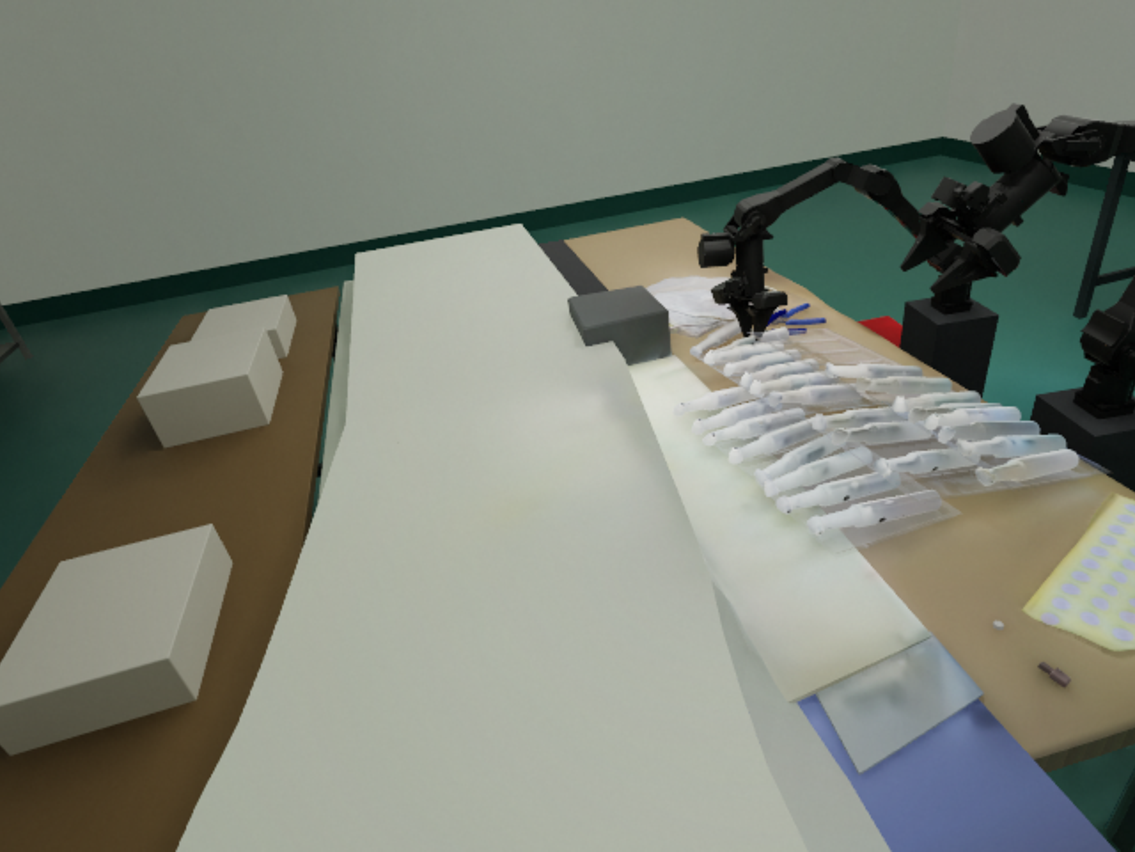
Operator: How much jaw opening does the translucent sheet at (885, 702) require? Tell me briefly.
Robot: 3.4in
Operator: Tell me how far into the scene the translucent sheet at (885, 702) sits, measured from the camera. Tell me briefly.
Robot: Roughly 28.2in from the viewpoint.
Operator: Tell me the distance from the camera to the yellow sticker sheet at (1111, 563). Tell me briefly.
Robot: About 33.5in.
